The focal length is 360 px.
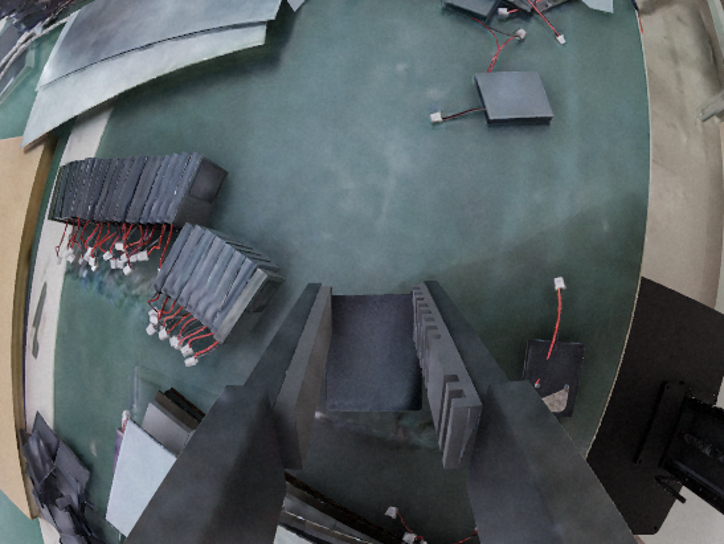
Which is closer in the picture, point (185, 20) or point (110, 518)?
point (110, 518)

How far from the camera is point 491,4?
137mm

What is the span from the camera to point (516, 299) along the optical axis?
0.134 m

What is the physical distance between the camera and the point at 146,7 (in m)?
0.152

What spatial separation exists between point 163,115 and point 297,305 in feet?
0.505

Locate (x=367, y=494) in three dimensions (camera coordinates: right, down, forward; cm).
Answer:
(0.3, 9.7, 13.5)

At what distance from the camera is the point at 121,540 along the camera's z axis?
0.148 metres

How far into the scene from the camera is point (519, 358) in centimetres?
13.2

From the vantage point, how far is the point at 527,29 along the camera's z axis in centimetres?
14.1

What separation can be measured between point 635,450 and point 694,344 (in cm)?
23.6

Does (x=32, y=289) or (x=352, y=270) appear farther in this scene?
(x=32, y=289)

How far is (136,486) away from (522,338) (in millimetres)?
175

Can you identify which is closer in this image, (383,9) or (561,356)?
(561,356)

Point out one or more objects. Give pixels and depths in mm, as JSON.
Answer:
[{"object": "long grey plate", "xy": [156, 5], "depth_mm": 151}]

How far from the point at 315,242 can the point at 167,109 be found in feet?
0.383

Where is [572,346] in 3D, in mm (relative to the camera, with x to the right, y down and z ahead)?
(85, 28, 124)

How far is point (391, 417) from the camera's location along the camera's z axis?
13.7 centimetres

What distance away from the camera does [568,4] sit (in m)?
0.139
